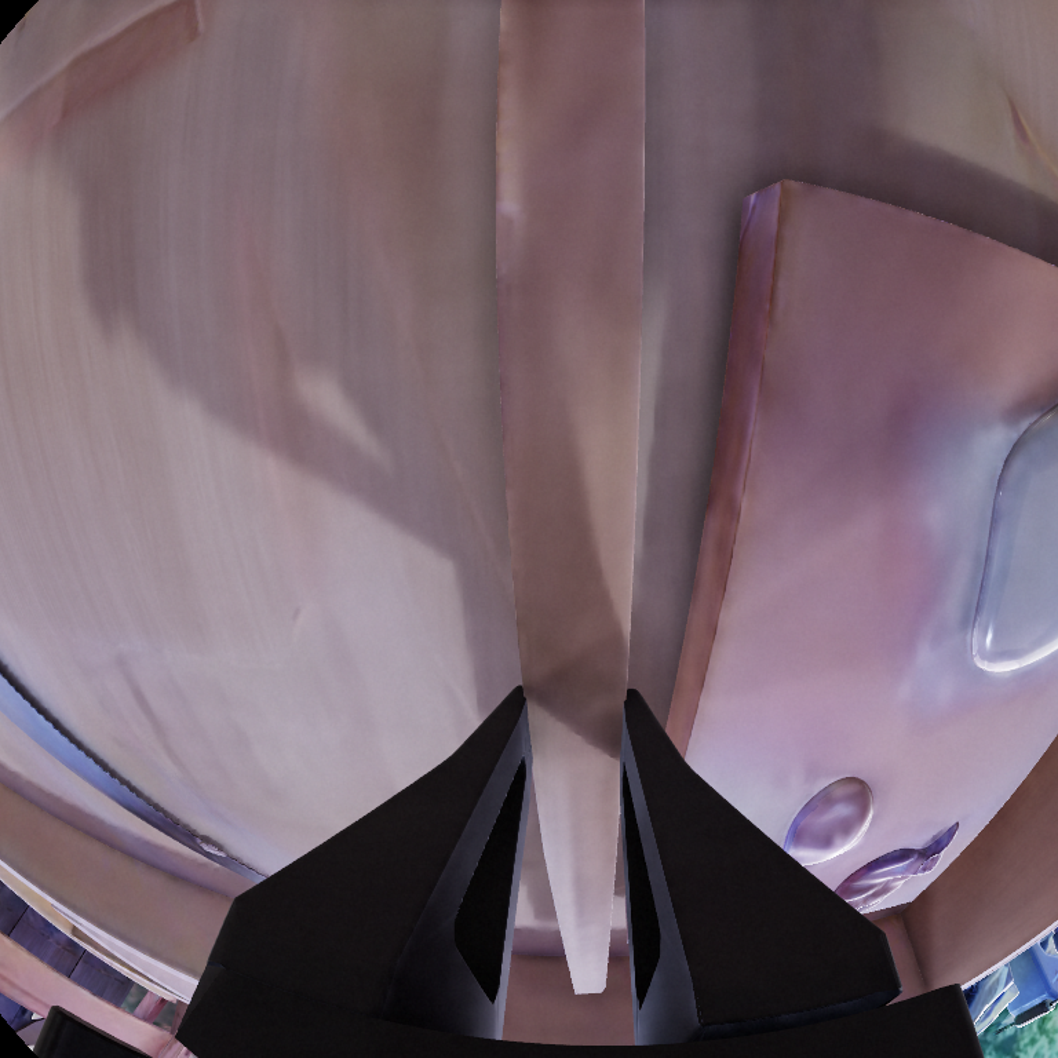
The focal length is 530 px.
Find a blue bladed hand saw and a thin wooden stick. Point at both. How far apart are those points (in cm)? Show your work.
Blue bladed hand saw: at (53, 740), depth ≈ 16.8 cm
Thin wooden stick: at (587, 163), depth ≈ 5.8 cm
Gap in the image plane ≈ 35.0 cm
Depth gap = 16.8 − 5.8 = 11.0 cm
Total distance = √(gap in the image plane² + depth gap²) = √(35.0² + 11.0²) = 36.7 cm
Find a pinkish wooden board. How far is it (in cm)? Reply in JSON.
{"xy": [854, 587], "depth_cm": 10.0}
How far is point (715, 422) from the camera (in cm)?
10.9
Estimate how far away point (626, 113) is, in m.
0.054
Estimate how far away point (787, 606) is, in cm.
10.1
